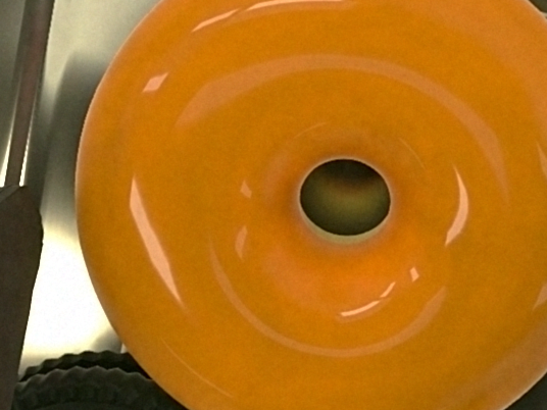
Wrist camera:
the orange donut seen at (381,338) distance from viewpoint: 14.4 centimeters
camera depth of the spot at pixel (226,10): 13.7 centimeters
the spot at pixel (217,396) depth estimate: 14.9 centimeters
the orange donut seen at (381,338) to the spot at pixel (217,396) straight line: 2.2 centimeters
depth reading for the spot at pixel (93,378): 16.6 centimeters
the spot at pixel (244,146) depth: 14.0 centimeters
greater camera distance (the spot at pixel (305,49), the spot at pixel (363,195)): the spot at pixel (363,195)
